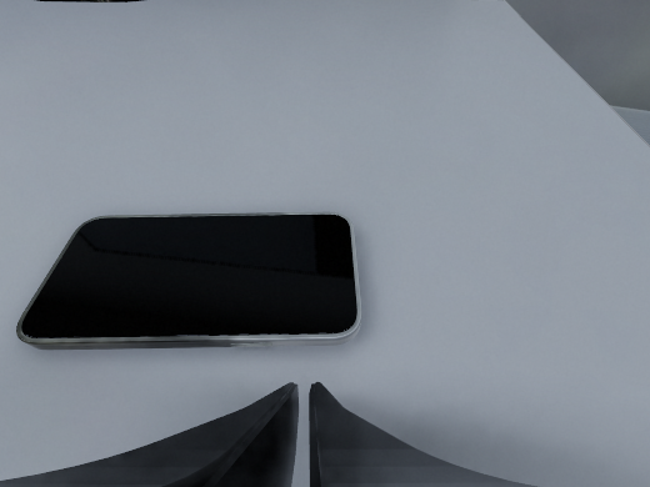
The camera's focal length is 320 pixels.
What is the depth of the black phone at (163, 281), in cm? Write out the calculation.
Actual span: about 14.9 cm
Edge pixels: (41, 283), (358, 278)
Span in pixels = sqrt((358 - 41)^2 + (283 - 278)^2) = 317 px
Distance from the camera = focal length * actual span / span in pixels = 320 * 14.9 / 317 = 15.0 cm
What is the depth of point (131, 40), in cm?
36.7
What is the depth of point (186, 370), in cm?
13.5
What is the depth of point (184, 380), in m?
0.13
